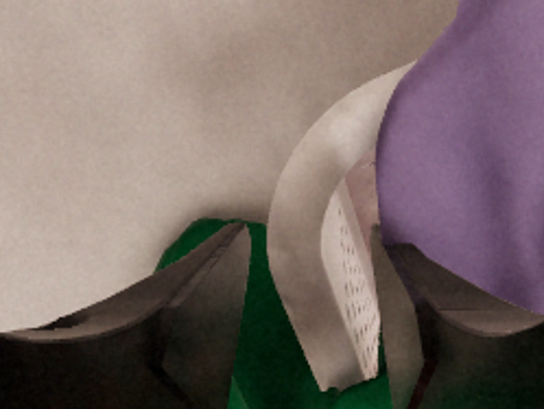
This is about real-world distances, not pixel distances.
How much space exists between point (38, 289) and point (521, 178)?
0.645 feet

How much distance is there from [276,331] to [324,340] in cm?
4.6

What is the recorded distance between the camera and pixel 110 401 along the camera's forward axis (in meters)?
0.069

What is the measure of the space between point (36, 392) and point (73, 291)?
179 millimetres

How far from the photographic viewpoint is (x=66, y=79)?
19.1cm

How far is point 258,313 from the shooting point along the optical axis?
17.9cm

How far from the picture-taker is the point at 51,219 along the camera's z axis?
0.683 ft

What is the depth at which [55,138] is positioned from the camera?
19.8cm

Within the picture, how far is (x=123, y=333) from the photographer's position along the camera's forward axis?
7.3 cm

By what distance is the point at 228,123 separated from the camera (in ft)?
0.683

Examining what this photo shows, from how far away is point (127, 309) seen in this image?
0.086 m

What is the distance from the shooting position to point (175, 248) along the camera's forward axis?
0.211 m

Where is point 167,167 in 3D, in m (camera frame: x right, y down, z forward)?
(-0.042, -0.014, 0.210)

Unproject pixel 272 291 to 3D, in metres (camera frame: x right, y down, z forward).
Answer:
(0.002, 0.035, 0.186)

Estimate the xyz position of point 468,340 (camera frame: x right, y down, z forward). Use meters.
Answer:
(0.026, 0.018, 0.059)
